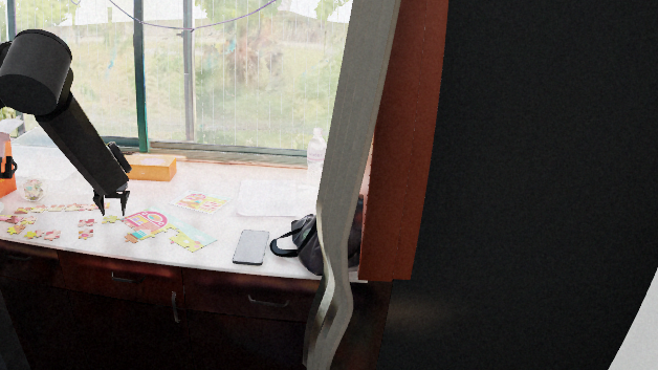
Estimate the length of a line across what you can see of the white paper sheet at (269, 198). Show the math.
Actual size ≈ 19.5 cm
Edge pixels: (239, 198), (295, 198)
Size in pixels = 295 − 239 = 56 px
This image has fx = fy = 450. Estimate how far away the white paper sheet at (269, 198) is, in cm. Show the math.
Depth = focal length × actual size / size in pixels = 450 × 19.5 / 56 = 156.7 cm
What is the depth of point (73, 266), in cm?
123.6
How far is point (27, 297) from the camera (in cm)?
131.0
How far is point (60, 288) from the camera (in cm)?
128.1
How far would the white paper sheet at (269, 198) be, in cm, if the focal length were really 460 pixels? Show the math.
Depth = focal length × actual size / size in pixels = 460 × 19.5 / 56 = 160.2 cm
